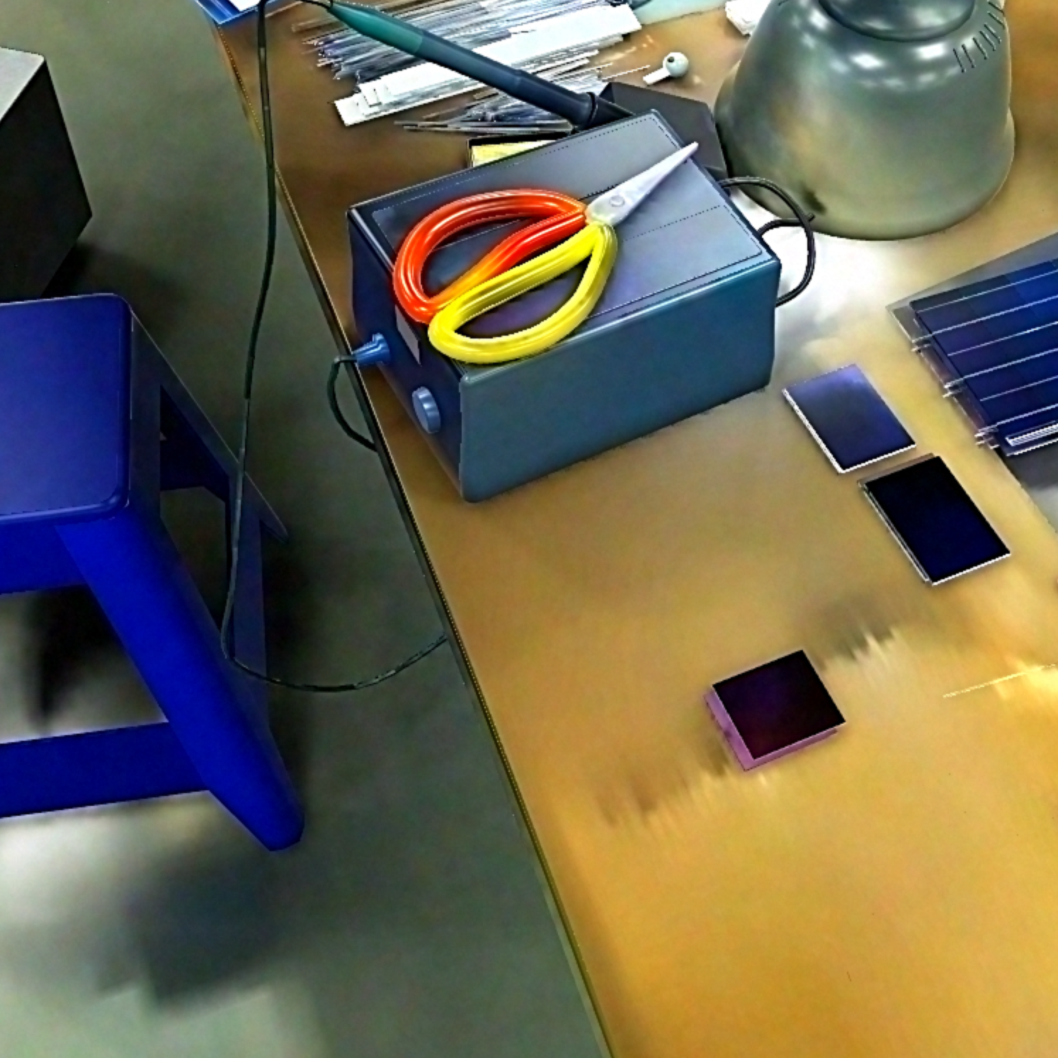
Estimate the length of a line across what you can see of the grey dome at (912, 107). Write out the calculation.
Physical size ≈ 18.5 cm
Endpoints: (764, 11), (1009, 169)
Size in pixels = sqrt((1009 - 764)^2 + (169 - 11)^2) = 292 px
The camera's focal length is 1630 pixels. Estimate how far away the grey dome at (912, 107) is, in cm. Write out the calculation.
Distance = focal length * physical size / size in pixels = 1630 * 18.5 / 292 = 103.3 cm
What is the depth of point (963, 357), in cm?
93.1
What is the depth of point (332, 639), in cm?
170.0
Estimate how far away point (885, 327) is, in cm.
96.6
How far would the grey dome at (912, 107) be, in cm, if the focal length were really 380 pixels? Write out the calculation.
Distance = focal length * physical size / size in pixels = 380 * 18.5 / 292 = 24.1 cm
